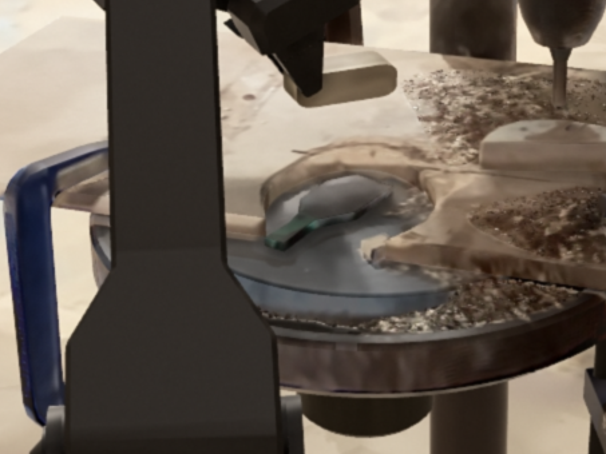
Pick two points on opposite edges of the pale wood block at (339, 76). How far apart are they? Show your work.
True size ≈ 2.9 cm
Edges: (336, 56), (344, 102)
Size in pixels = √((344 − 336)² + (102 − 56)²) = 47 px
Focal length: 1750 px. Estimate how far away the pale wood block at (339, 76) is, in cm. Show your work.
Depth = focal length × true size / size in pixels = 1750 × 2.9 / 47 = 108.0 cm
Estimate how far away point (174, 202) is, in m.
0.586
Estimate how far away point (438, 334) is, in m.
0.883
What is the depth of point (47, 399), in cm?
104.2
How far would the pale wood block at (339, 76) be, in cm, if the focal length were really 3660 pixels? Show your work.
Depth = focal length × true size / size in pixels = 3660 × 2.9 / 47 = 225.8 cm
